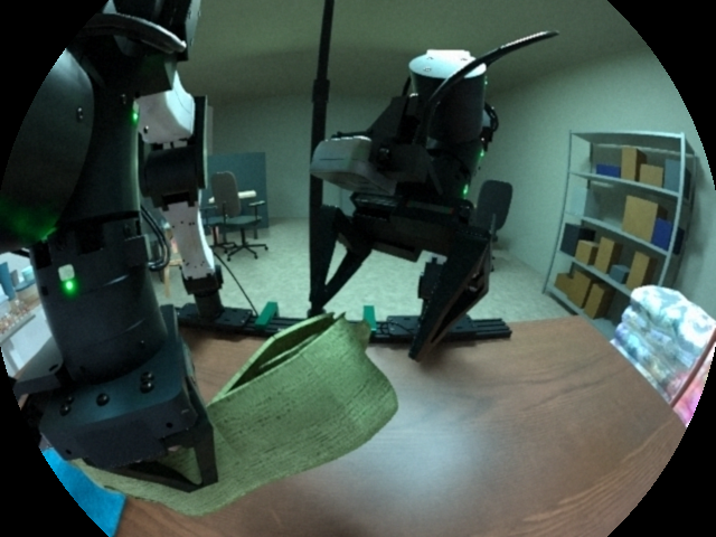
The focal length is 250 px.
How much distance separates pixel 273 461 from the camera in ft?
0.370

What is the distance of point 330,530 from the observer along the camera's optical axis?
16.9 cm

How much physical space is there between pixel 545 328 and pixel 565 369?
0.166m

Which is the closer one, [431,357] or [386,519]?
[386,519]

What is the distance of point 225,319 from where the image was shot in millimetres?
496

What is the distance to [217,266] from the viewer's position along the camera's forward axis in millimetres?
464

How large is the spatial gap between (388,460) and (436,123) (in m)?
0.377

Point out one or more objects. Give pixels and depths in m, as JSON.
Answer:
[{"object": "green cloth", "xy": [302, 427], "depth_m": 0.122}]

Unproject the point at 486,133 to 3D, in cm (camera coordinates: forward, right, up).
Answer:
(21.1, 13.2, 13.9)

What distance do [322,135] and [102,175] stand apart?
1.255 feet

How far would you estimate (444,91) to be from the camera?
112 millimetres

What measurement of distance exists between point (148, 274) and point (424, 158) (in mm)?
140

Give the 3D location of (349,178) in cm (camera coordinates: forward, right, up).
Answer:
(13.2, -0.5, 4.9)

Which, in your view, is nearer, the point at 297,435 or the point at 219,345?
the point at 297,435

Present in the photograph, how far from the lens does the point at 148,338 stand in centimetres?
7.1

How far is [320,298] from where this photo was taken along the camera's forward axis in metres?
0.206

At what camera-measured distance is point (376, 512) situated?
193 mm
